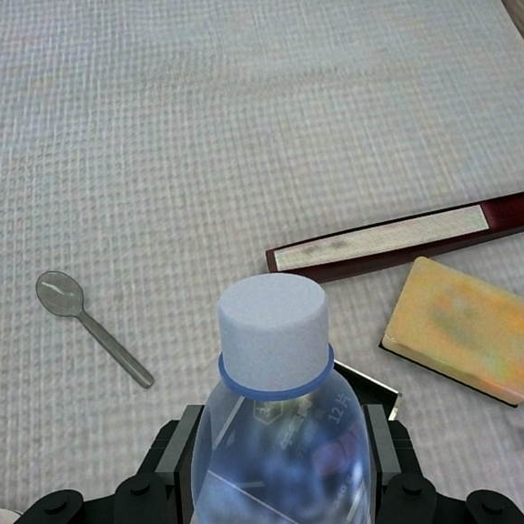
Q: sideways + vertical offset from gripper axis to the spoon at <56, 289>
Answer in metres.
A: 0.198m left, 0.018m down
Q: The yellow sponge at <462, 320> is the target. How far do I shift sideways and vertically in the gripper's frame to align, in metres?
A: 0.119m right, 0.027m down
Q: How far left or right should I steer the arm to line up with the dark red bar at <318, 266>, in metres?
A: 0.015m right
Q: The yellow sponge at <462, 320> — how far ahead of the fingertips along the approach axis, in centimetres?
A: about 17.9cm
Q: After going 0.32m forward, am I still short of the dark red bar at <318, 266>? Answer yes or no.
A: no
